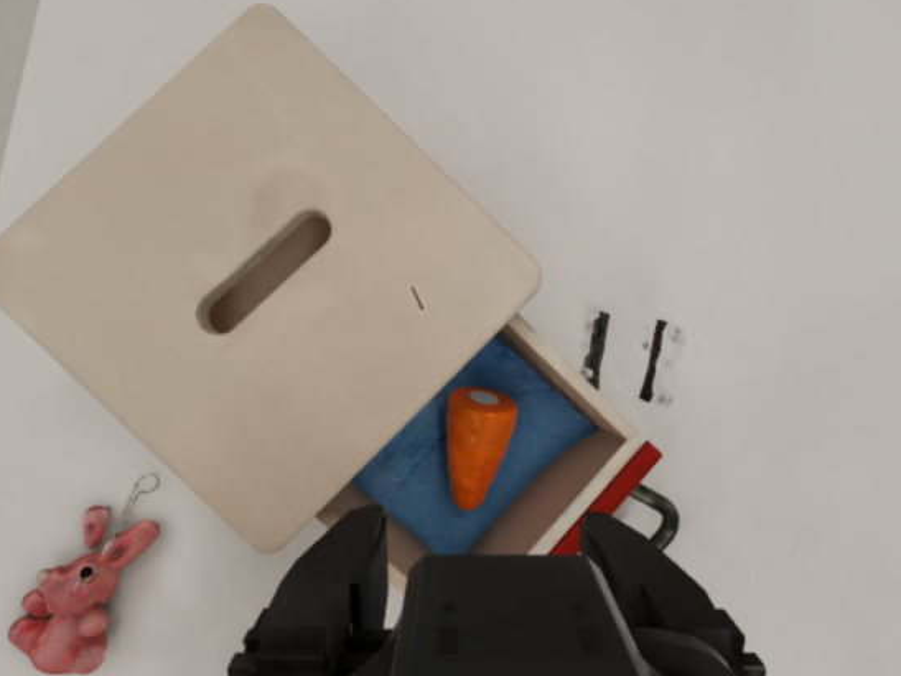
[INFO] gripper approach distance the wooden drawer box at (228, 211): 0.06 m.
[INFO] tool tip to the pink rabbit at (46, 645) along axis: 0.10 m.
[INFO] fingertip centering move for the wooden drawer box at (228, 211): 0.09 m to the left, then 0.10 m up.
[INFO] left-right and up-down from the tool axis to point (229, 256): 0.09 m to the left, then 0.08 m up.
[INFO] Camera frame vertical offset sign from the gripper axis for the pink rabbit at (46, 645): Down.
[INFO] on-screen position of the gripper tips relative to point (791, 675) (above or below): Above.
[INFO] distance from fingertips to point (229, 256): 0.14 m.
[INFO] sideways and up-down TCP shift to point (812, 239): 0.22 m to the right, then 0.09 m up.
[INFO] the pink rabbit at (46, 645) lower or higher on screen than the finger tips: Lower.
